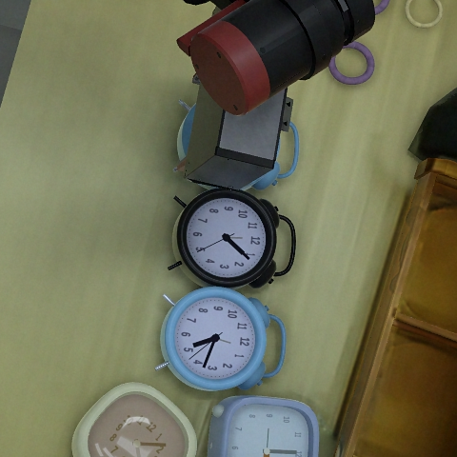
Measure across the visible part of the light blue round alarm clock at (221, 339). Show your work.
Actual span ≈ 8.6 cm
Edge pixels: (216, 390), (227, 288)
Span in the image = sqrt((227 - 216)^2 + (390 - 288)^2) = 103 px
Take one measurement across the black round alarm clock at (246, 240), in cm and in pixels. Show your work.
Actual span ≈ 11.2 cm
Edge pixels: (172, 234), (296, 244)
Span in the image = sqrt((296 - 172)^2 + (244 - 234)^2) = 124 px
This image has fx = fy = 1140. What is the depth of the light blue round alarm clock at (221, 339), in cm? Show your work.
Distance = focal length * actual span / span in the image = 1140 * 8.6 / 103 = 95.2 cm
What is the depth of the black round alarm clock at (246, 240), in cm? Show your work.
Distance = focal length * actual span / span in the image = 1140 * 11.2 / 124 = 103.0 cm
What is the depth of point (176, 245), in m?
0.977
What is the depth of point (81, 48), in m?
1.031
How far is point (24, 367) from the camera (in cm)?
97.8
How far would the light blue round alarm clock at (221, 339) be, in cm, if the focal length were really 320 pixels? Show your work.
Distance = focal length * actual span / span in the image = 320 * 8.6 / 103 = 26.7 cm
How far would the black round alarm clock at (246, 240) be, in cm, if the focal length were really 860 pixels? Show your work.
Distance = focal length * actual span / span in the image = 860 * 11.2 / 124 = 77.7 cm
